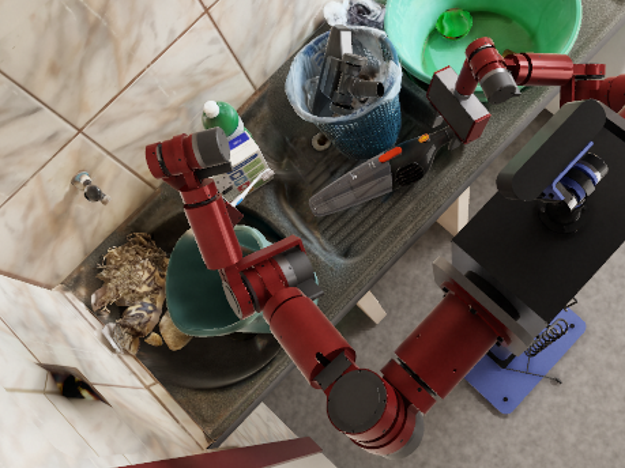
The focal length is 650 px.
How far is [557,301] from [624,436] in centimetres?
143.8

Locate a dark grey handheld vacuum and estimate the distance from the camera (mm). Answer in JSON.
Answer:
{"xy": [415, 165], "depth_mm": 1501}

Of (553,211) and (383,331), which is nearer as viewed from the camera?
(553,211)

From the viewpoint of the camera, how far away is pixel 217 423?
145.1 cm

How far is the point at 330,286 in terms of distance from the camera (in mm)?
1498

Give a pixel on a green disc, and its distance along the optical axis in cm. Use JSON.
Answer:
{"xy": [456, 25], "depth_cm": 175.3}

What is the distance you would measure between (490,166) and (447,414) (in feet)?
2.98

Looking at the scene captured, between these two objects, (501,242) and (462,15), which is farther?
(462,15)

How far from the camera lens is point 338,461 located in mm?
2202

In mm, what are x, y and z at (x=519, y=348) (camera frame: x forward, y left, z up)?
(975, -318, -177)

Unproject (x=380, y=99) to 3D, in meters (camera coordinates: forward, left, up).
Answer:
(1.400, -0.148, 0.292)

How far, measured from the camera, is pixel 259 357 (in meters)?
1.65

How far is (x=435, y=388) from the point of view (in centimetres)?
95.7

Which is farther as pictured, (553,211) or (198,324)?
(198,324)

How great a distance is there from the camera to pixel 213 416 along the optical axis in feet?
4.79

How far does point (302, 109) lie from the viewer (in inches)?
57.85

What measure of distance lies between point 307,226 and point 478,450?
106.0cm

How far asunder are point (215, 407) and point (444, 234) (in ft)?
3.85

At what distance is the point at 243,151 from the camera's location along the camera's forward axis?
4.716 feet
